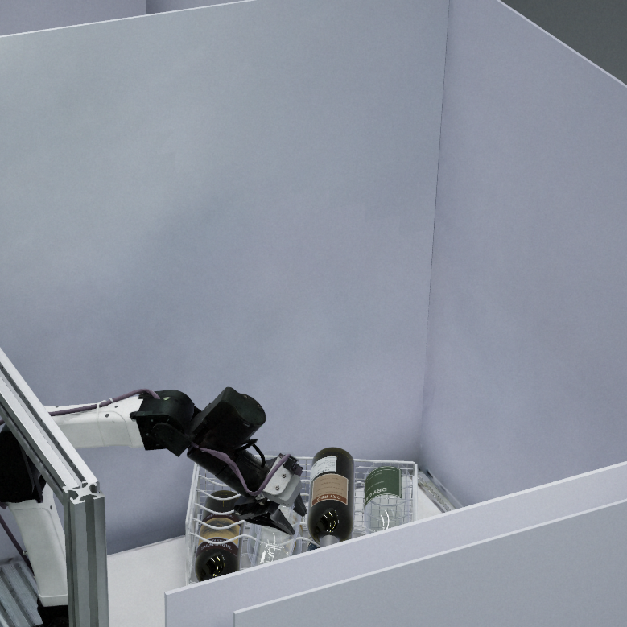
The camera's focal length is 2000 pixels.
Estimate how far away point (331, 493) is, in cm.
321.6
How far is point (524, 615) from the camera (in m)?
2.01
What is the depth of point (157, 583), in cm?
330.2
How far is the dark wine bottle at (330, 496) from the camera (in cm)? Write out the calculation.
True span ~ 7.3 cm
Opposite edges: (309, 496), (354, 498)
Span in the image = sqrt((354 - 309)**2 + (498 - 496)**2) = 45 px
Distance = focal length * true span / span in the image = 2000 * 7.3 / 45 = 324.4 cm
